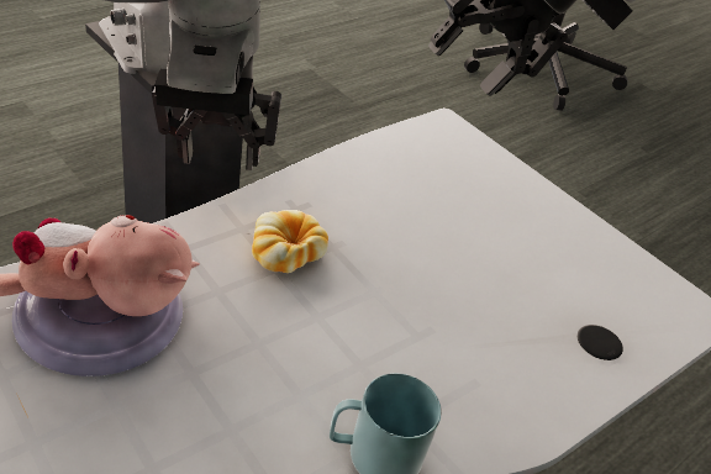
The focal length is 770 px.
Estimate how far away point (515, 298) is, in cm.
101.7
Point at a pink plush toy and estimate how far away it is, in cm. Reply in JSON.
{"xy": [125, 277], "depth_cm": 80.6}
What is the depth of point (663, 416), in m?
1.791
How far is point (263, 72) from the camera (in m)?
2.766
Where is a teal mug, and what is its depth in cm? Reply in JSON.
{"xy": [399, 424], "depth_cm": 81.8}
